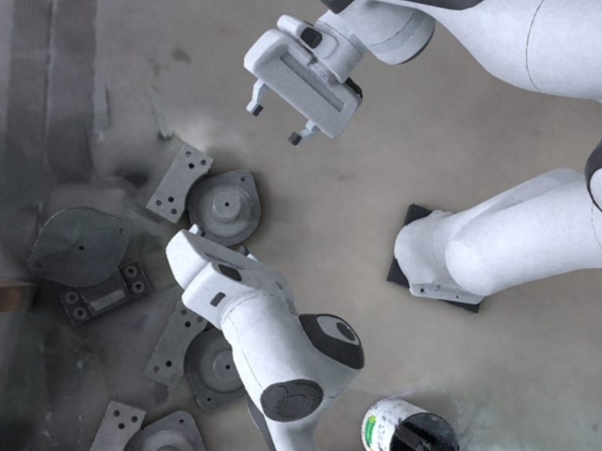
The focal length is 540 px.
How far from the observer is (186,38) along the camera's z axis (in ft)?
3.607

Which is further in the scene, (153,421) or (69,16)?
(69,16)

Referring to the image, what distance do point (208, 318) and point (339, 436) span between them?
51.4 cm

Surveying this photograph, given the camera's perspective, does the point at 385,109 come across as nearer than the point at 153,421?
No

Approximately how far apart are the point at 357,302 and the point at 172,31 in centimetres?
66.9

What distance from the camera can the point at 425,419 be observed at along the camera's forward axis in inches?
36.41

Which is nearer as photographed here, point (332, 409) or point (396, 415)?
point (396, 415)

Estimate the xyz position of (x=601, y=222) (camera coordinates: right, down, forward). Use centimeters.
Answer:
(32.6, -0.3, 58.2)

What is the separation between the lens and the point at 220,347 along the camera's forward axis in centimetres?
101.0

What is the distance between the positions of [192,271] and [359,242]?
20.34 inches

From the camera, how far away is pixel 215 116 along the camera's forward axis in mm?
1087

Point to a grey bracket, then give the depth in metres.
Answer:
(221,197), 0.988 metres

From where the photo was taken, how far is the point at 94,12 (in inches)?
42.11

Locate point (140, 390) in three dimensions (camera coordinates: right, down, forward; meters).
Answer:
(-0.295, 0.303, 0.983)

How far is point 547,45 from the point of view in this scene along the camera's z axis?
49.2 cm

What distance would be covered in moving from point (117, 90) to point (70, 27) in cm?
15.4

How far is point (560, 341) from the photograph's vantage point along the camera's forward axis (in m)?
1.167

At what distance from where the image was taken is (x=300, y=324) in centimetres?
65.3
